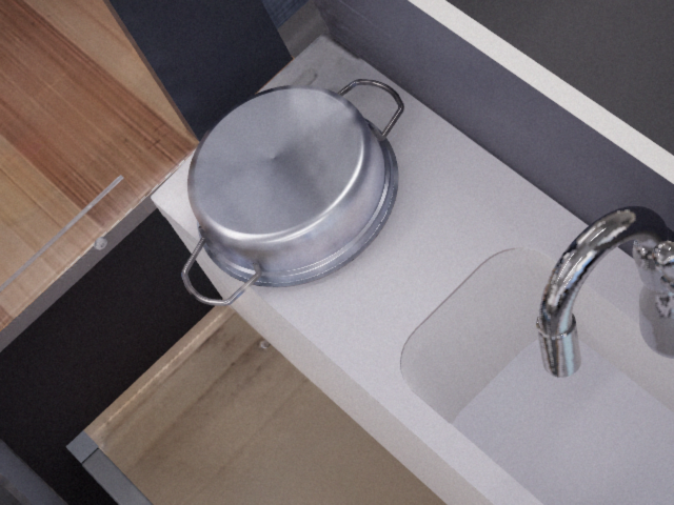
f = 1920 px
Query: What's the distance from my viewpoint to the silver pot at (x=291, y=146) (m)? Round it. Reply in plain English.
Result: The silver pot at (x=291, y=146) sits about 0.88 m away.
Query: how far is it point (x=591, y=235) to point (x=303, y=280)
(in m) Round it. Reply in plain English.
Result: The distance is about 0.19 m.
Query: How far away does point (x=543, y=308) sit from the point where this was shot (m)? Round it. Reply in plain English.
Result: I'd say 0.73 m.
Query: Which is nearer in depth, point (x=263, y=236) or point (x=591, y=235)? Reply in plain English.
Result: The nearer one is point (x=591, y=235).
